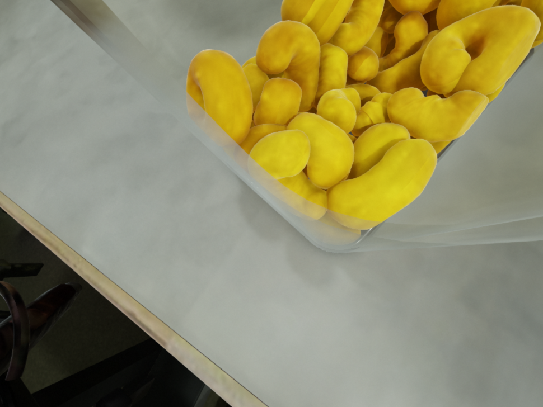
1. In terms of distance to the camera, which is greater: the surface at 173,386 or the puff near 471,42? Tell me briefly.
The surface at 173,386, I'd say.
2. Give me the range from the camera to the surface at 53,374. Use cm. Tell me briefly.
90 centimeters.
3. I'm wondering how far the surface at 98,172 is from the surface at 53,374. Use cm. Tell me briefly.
I get 144 centimeters.
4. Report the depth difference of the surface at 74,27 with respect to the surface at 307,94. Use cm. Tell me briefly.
The surface at 74,27 sits 12 centimeters further back.
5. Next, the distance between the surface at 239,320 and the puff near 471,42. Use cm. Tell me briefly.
Roughly 14 centimeters in a straight line.
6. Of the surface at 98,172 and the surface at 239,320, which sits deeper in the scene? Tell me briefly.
I'd go with the surface at 98,172.
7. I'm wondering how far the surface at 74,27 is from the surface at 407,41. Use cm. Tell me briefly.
Roughly 33 centimeters.
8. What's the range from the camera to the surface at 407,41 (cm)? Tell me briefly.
8 centimeters.
